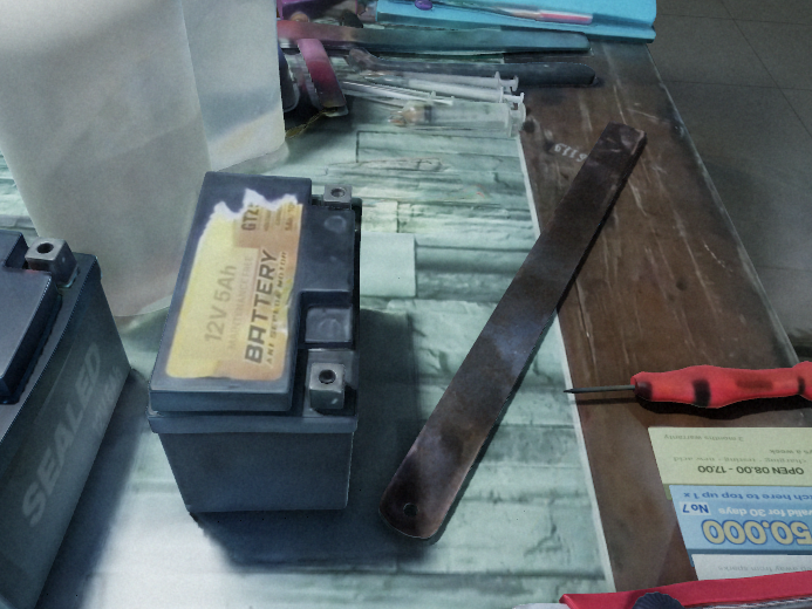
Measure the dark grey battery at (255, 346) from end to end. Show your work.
Physical size ≈ 13.8 cm
Edges: (245, 510), (267, 175)
Apparent size = sqrt((267 - 245)^2 + (510 - 175)^2) = 336 px
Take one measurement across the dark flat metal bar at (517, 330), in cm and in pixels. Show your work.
Physical size ≈ 2.8 cm
Edges: (489, 316), (537, 341)
Apparent size = sqrt((537 - 489)^2 + (341 - 316)^2) = 54 px
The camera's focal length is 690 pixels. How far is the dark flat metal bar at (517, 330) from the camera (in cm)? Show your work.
Distance = focal length * physical size / apparent size = 690 * 2.8 / 54 = 35.8 cm
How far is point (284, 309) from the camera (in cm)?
24.6
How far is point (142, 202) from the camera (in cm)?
29.6
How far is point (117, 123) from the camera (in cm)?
26.4
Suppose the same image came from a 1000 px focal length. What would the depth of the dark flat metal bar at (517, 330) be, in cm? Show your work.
Distance = focal length * physical size / apparent size = 1000 * 2.8 / 54 = 51.9 cm
